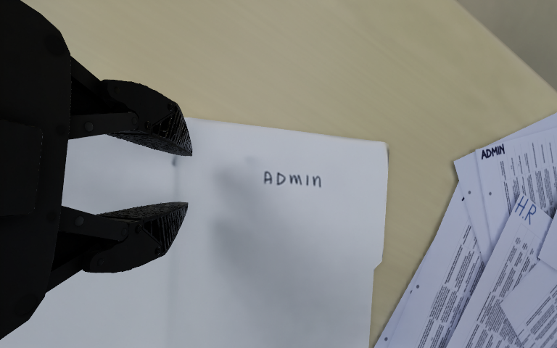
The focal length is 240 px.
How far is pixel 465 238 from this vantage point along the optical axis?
12.23 inches

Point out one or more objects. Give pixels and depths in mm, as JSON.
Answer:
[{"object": "sheet", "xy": [515, 246], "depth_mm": 319}]

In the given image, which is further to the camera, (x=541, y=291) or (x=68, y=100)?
(x=541, y=291)

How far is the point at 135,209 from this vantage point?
151 millimetres

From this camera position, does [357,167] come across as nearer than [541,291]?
Yes

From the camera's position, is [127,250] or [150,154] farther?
[150,154]

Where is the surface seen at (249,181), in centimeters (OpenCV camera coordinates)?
(-2.9, 0.8, 24.5)

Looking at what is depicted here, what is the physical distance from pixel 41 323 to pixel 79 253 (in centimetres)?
19.0

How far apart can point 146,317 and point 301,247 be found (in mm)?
161

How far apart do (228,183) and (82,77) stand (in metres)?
0.157

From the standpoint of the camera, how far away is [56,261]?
0.297 feet

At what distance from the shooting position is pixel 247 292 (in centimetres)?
24.7

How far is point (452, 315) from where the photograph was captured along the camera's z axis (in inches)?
12.14

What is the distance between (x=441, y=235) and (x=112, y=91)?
356 millimetres

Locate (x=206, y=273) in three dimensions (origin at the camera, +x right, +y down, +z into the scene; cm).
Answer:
(-7.1, 9.8, 23.7)

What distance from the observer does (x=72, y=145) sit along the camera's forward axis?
0.682 feet

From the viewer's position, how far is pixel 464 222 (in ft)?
1.016

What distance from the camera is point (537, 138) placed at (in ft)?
1.100
